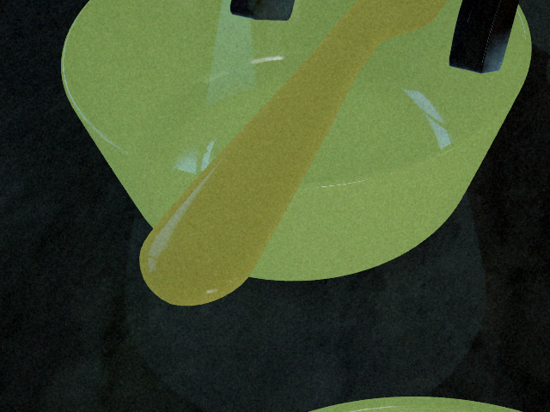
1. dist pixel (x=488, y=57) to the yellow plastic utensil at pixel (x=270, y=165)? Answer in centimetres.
about 5.3cm
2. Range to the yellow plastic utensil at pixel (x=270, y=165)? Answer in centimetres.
about 18.1cm
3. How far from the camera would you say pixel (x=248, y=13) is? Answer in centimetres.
about 20.7cm
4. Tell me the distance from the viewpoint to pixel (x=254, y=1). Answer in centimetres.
about 20.6cm
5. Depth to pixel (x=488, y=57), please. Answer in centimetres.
about 18.8cm
